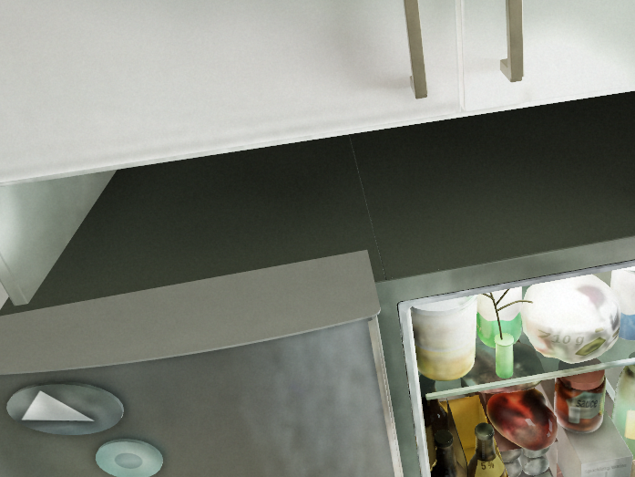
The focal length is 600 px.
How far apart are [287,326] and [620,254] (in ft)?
1.12

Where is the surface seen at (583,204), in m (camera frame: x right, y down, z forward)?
(0.285, -0.036, 0.628)

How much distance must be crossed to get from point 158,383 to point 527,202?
1.401 feet

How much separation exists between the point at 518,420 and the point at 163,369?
683mm

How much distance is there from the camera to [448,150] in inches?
31.65

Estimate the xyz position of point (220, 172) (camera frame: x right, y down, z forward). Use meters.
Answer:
(-0.139, -0.095, 0.875)

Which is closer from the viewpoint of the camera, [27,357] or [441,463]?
[27,357]

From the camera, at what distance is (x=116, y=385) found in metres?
0.48

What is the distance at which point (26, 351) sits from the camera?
0.50 metres

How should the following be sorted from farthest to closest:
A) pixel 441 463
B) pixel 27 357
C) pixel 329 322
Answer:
pixel 441 463
pixel 27 357
pixel 329 322

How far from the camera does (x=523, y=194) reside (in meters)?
0.67

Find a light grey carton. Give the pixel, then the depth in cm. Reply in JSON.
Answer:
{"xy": [605, 456], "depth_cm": 92.2}

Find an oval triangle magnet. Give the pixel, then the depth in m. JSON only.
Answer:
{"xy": [103, 408], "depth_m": 0.488}

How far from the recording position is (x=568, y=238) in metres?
0.58

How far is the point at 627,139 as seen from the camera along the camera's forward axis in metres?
0.74

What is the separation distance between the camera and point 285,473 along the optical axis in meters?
0.54

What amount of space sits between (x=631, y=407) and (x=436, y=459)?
1.157ft

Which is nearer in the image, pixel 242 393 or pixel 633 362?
pixel 242 393

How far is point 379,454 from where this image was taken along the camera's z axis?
1.766 feet

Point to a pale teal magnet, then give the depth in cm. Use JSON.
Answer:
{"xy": [138, 461], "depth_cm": 52.2}
